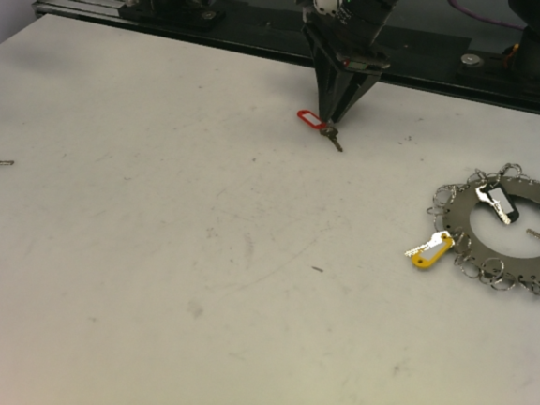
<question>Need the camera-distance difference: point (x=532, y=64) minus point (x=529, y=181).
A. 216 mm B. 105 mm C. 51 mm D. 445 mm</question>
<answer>B</answer>
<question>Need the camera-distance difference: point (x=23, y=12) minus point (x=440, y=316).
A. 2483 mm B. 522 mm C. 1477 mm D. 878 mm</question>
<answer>B</answer>
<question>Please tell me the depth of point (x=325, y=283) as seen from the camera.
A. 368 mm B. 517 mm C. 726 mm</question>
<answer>B</answer>
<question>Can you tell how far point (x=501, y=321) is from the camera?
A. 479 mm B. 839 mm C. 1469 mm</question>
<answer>A</answer>
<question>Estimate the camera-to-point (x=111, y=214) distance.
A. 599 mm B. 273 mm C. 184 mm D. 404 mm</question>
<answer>A</answer>
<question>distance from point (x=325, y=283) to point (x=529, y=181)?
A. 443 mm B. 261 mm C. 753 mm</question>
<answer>B</answer>
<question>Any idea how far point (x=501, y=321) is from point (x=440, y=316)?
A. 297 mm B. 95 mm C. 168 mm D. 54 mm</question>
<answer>D</answer>
